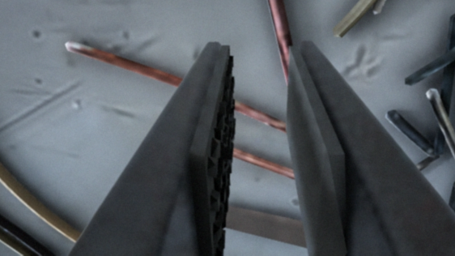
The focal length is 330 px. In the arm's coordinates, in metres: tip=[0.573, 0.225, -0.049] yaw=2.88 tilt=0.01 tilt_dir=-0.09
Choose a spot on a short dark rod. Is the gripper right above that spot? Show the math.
Short dark rod: at (409, 130)
Spot straight below the gripper: (258, 40)
Offset right in the picture ≈ 0.066 m
Offset up in the picture ≈ -0.039 m
Picture right, in the arm's axes = (cos(yaw), sin(yaw)) = (cos(2.88), sin(2.88)) = (-0.966, 0.259)
Picture up, in the arm's axes = (-sin(yaw), cos(yaw)) = (-0.259, -0.966)
Move = offset right × picture right + offset up × picture up = 0.066 × (-0.966, 0.259) + (-0.039) × (-0.259, -0.966) = (-0.054, 0.055) m
New position = tip + move = (0.573, 0.225) + (-0.054, 0.055) = (0.519, 0.280) m
Distance to move = √((-0.054)² + 0.055²) = 0.077 m
Lined up (within 0.02 m)? 0.077 ≥ 0.02, so no
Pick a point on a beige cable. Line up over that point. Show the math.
Beige cable: at (67, 228)
Spot straight below the gripper: (258, 40)
Offset right in the picture ≈ -0.102 m
Offset up in the picture ≈ -0.100 m
Picture right, in the arm's axes = (cos(yaw), sin(yaw)) = (cos(2.88), sin(2.88)) = (-0.966, 0.259)
Picture up, in the arm's axes = (-sin(yaw), cos(yaw)) = (-0.259, -0.966)
Move = offset right × picture right + offset up × picture up = -0.102 × (-0.966, 0.259) + (-0.100) × (-0.259, -0.966) = (0.124, 0.070) m
New position = tip + move = (0.573, 0.225) + (0.124, 0.070) = (0.697, 0.295) m
Distance to move = √(0.124² + 0.070²) = 0.142 m
Lined up to begin with (within 0.02 m)? 0.142 ≥ 0.02, so no
